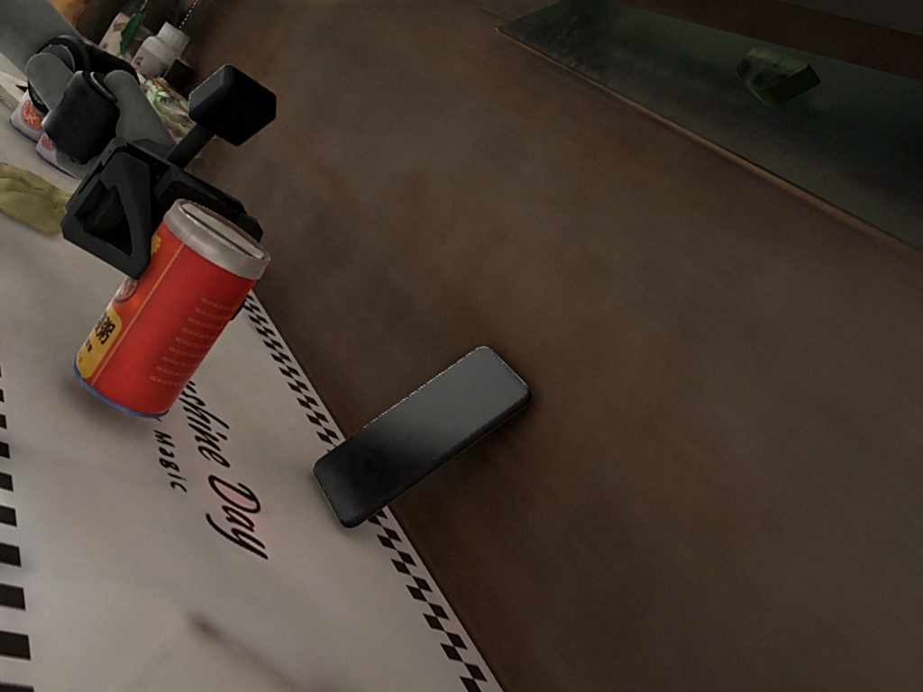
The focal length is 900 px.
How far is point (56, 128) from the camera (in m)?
0.631
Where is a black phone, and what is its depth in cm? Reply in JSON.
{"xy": [461, 390], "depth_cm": 66.4}
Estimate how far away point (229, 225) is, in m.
0.570
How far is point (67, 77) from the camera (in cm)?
64.4
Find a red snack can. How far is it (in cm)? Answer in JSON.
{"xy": [158, 349], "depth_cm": 52.5}
